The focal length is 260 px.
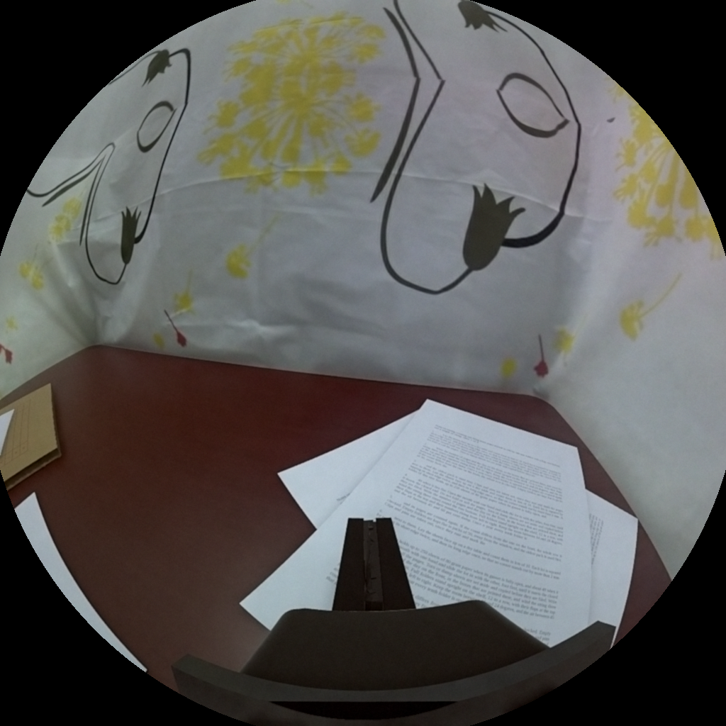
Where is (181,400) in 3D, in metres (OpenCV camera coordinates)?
(-0.231, 0.048, 0.273)

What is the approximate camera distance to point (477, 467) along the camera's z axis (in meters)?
0.215

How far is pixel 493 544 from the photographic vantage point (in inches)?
5.48

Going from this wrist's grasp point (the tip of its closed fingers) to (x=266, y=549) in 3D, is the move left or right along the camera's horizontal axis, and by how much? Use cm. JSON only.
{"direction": "left", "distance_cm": 6.6}

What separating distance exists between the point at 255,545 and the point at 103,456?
0.195 m

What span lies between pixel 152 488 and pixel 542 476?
1.178ft

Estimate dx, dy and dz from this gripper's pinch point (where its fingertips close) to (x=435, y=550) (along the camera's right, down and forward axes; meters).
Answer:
(0.046, 0.049, 0.047)

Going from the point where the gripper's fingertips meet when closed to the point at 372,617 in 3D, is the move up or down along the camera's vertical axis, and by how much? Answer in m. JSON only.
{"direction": "up", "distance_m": 0.052}

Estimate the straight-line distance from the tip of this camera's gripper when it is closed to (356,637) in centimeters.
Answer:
9.5

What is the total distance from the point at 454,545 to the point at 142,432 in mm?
316

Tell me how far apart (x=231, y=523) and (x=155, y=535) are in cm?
6.3

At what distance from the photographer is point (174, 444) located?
0.204 meters

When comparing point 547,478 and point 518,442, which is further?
point 518,442

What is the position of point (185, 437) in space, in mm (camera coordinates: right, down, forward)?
(-183, 76, 218)

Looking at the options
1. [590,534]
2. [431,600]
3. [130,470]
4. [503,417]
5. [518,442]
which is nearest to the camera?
[431,600]

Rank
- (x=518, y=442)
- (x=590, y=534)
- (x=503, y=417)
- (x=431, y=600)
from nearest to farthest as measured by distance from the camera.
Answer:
(x=431, y=600) → (x=590, y=534) → (x=518, y=442) → (x=503, y=417)

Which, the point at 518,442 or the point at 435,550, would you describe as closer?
the point at 435,550

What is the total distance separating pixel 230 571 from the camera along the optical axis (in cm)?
11.2

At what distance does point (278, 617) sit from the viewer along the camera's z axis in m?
0.089

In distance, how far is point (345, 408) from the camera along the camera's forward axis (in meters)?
0.304

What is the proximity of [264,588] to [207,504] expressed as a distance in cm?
8.4

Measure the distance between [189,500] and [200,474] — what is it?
0.096ft

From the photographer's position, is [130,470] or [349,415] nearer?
[130,470]

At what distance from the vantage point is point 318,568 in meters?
0.124

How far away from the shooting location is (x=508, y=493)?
0.184 metres

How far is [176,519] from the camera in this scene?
0.440ft

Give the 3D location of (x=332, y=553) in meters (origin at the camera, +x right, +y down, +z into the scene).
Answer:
(-0.020, 0.122, 0.135)
